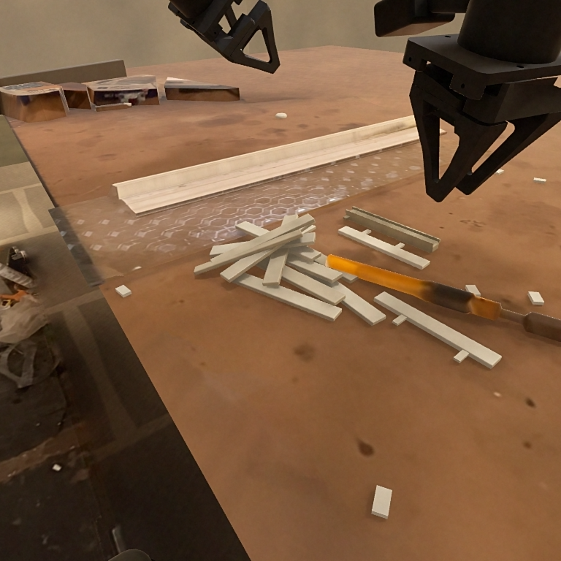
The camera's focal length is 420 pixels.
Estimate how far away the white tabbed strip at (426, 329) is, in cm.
26.2
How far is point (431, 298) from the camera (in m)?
0.287
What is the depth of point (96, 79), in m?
1.050
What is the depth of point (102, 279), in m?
0.319
